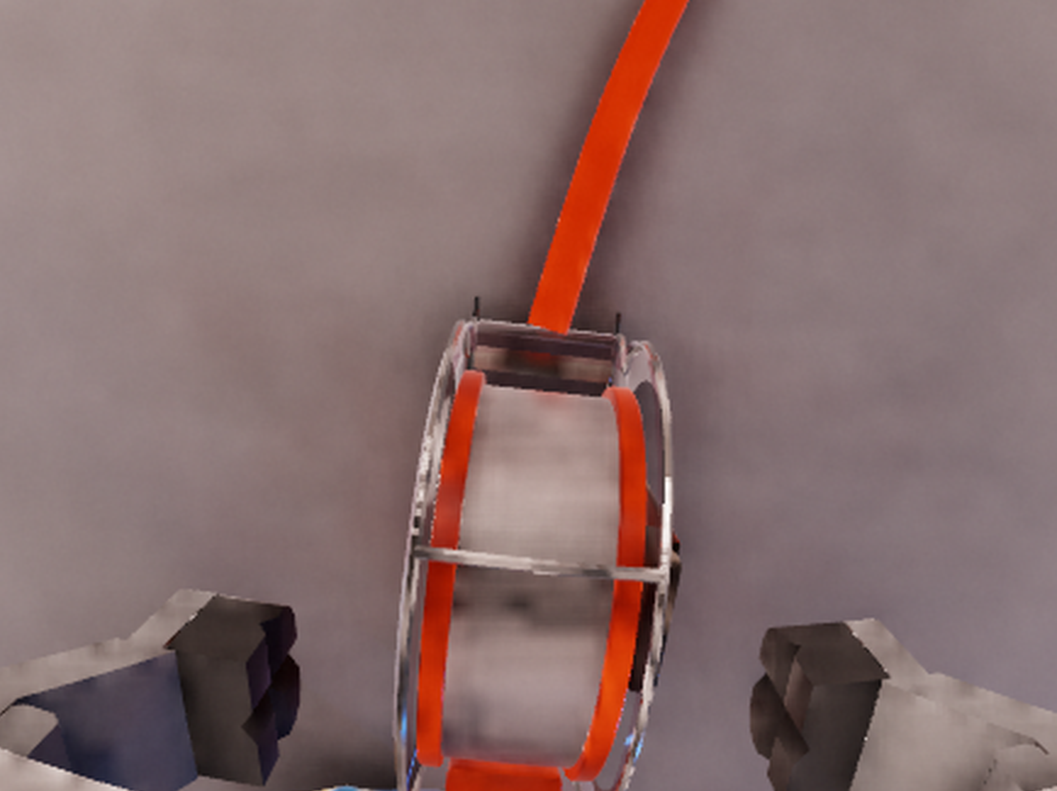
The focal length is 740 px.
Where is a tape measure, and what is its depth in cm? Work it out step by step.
Location: (595, 590)
Endpoints: (440, 367), (667, 392)
Size in pixels = √((667 - 440)² + (392 - 367)²) = 228 px
Actual size ≈ 2.4 cm
Depth = focal length · actual size / size in pixels = 740 · 2.4 / 228 = 7.8 cm
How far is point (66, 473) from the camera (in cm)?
12.2
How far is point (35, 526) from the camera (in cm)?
12.3
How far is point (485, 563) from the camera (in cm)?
6.4
